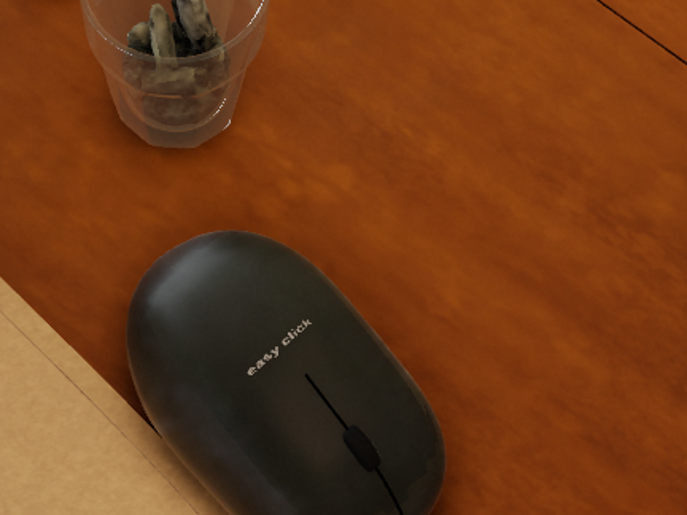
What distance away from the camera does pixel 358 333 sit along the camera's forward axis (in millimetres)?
1116

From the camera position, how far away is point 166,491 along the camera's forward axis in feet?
3.694

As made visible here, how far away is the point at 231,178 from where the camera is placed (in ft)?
3.843

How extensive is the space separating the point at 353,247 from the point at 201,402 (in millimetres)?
79

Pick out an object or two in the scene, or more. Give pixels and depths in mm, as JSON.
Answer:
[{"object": "black computer mouse", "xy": [310, 367], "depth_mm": 1107}]

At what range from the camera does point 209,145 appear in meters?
1.176

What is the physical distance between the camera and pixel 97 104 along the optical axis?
1182 mm

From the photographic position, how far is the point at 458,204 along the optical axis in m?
1.169

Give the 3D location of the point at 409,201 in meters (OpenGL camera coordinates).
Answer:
(0.018, 0.016, -1.169)

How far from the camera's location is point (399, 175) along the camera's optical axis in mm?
1173

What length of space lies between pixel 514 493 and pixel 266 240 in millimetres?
95

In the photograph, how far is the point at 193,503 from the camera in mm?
1124

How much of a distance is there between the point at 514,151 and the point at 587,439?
0.091m

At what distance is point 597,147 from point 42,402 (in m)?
0.173

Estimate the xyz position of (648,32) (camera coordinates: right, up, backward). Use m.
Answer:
(0.087, 0.064, -1.196)
